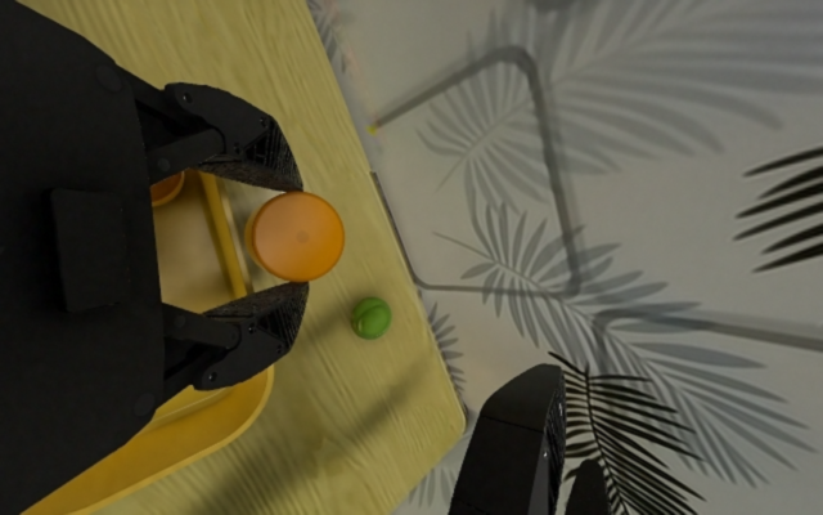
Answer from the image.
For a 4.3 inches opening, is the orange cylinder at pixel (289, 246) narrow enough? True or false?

true

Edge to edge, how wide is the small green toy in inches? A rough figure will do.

2 inches

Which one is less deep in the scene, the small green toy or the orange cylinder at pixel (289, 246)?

the orange cylinder

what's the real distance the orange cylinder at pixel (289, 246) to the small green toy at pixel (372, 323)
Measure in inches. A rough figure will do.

6 inches

